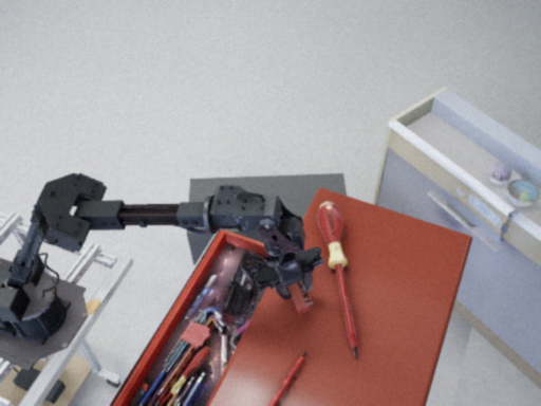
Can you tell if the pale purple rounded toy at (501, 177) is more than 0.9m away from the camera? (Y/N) Y
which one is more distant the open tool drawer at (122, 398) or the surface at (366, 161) surface at (366, 161)
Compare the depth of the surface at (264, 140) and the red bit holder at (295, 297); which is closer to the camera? red bit holder at (295, 297)
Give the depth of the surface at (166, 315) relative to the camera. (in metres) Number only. 1.05
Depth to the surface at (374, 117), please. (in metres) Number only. 2.59
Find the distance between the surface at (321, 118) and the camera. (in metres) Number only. 2.59
